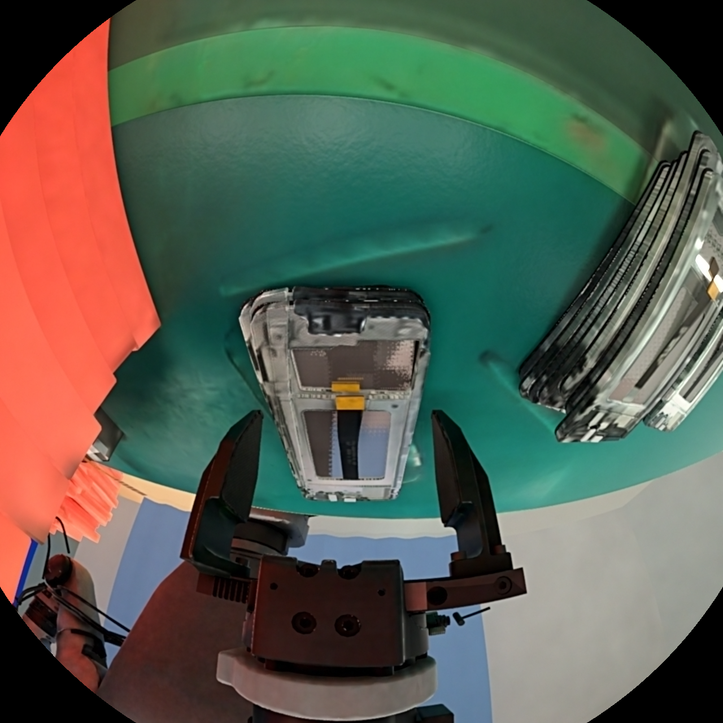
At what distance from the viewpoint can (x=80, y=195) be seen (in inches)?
2.42

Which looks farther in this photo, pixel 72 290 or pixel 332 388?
pixel 332 388

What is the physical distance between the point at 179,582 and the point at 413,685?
30.8 cm

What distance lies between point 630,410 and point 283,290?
0.191 m

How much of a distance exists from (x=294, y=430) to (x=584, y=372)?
0.149 metres

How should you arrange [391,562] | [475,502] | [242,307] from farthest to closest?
[242,307] > [475,502] > [391,562]

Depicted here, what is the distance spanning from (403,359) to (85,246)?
0.142 metres

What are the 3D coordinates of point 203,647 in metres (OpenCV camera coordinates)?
(-0.139, 0.251, 0.141)

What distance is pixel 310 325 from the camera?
0.365 feet

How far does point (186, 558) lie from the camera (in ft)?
0.246

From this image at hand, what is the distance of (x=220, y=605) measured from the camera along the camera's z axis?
191mm

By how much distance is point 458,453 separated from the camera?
10.3 centimetres

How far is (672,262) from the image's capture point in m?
0.065

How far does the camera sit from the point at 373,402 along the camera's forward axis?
5.46 inches

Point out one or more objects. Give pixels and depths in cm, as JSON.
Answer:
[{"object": "silver framed screen assembly", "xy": [355, 436], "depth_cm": 15.2}]

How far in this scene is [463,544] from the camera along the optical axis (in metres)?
0.093

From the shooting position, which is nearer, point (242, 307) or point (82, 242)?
point (82, 242)

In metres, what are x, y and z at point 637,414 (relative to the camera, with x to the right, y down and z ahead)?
(0.165, 0.032, 0.118)
